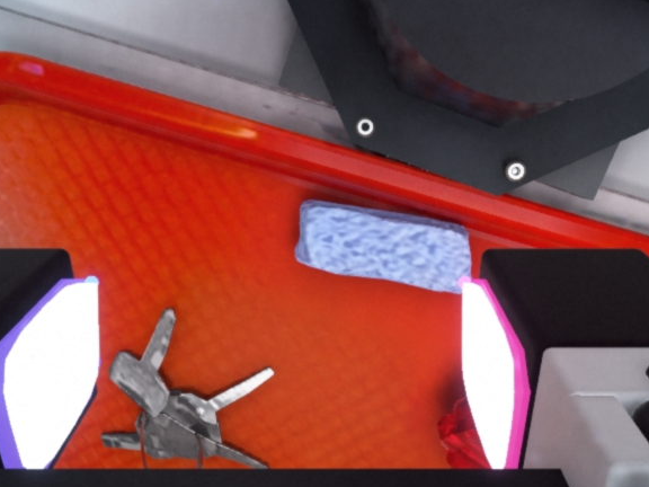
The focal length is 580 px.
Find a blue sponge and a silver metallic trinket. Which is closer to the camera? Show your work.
Blue sponge: at (340, 232), depth: about 24.0 cm
Silver metallic trinket: at (188, 425), depth: about 27.9 cm
Comparison: 24.0 < 27.9
Closer to the camera: blue sponge
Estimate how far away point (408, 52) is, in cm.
17.9
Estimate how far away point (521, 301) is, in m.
0.076
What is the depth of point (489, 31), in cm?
16.5
